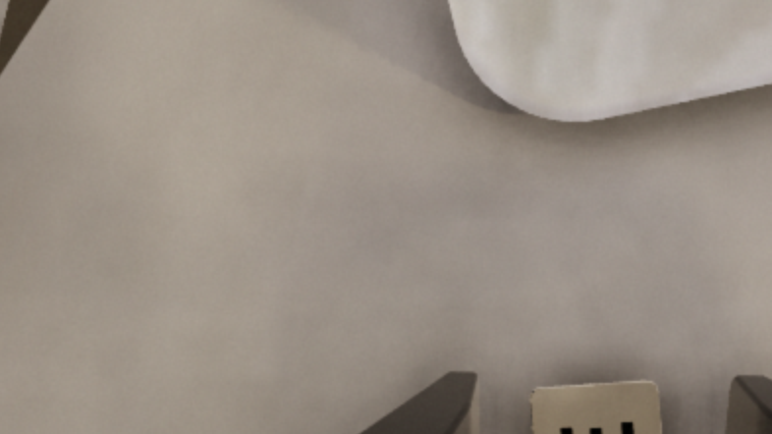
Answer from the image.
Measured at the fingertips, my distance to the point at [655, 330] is 2 cm.
